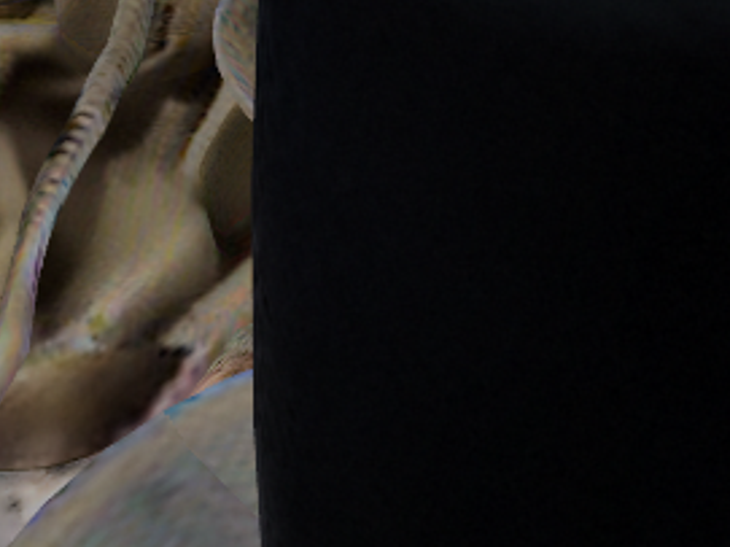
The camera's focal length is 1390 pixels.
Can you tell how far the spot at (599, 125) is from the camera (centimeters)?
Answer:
~6.5 centimeters.
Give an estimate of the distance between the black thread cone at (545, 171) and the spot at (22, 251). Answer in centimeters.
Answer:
~32.2 centimeters.
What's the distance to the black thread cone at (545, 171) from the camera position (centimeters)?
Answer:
~6.7 centimeters.
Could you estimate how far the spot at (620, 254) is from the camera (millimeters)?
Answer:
~69 millimeters.
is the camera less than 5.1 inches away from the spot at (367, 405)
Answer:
Yep.
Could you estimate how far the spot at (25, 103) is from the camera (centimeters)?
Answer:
~58.7 centimeters.
